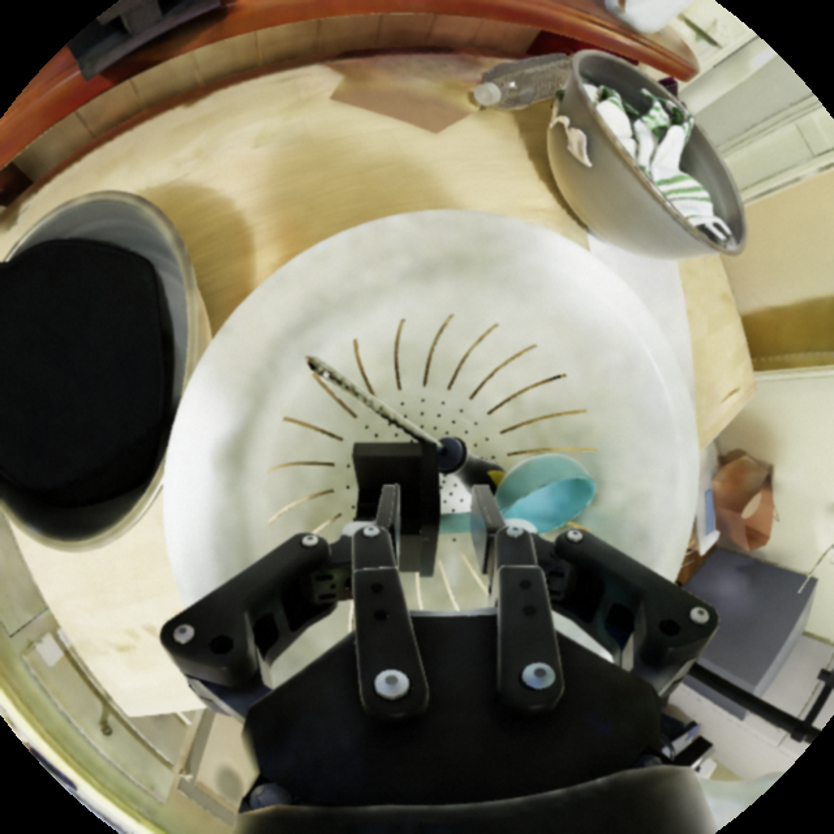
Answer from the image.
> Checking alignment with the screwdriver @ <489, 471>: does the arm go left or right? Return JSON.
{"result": "right"}
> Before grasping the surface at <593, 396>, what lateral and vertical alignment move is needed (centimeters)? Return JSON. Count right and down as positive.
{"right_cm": 10.3, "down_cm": -3.7}
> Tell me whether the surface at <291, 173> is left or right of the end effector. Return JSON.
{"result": "left"}
